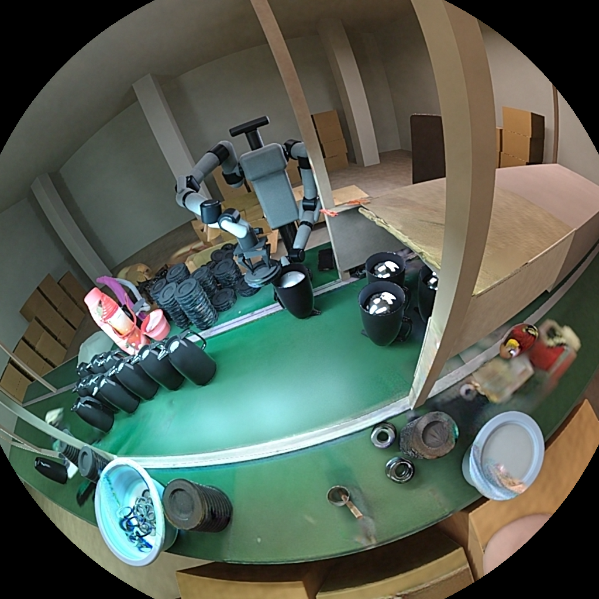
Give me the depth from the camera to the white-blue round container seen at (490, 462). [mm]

259 millimetres.

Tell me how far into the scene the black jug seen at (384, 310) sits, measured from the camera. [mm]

569 millimetres.

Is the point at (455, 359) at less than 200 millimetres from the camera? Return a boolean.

False

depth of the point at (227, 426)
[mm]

632 millimetres.

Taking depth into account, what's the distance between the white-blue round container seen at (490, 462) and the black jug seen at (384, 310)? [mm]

460 millimetres.

